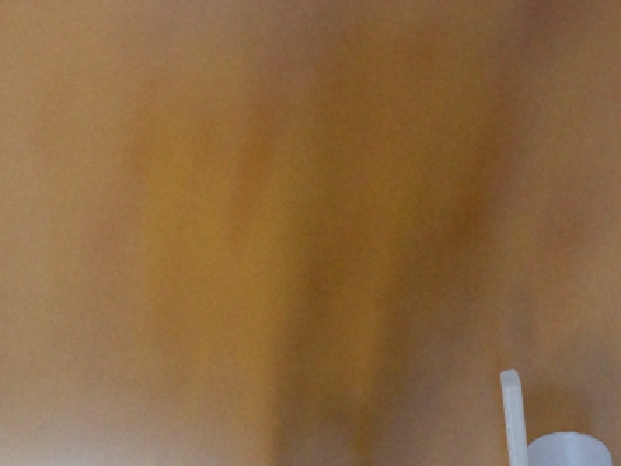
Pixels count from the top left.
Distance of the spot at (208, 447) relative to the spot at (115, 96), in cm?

4.5

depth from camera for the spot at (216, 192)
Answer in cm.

10.1

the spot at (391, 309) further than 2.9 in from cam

yes

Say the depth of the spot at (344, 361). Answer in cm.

10.9

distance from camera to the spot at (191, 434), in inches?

4.5

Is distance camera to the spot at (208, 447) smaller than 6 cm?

no

